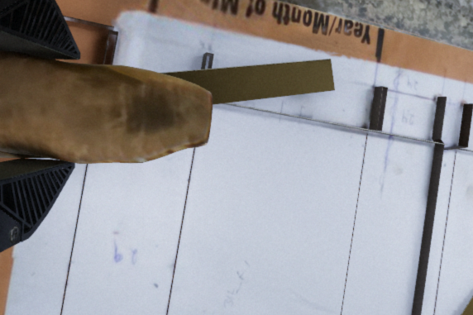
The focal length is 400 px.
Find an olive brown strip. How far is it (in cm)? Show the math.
Location: (236, 78)
Edges: (246, 65), (249, 100)
Size in pixels = sqrt((249 - 246)^2 + (100 - 65)^2) = 35 px
Actual size ≈ 2.4 cm
Distance from the camera = focal length * actual size / size in pixels = 400 * 2.4 / 35 = 27.4 cm
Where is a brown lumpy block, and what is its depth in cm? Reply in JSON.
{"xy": [6, 83], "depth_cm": 16.3}
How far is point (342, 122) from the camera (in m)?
0.302
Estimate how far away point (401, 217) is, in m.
0.316
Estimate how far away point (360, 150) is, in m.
0.306
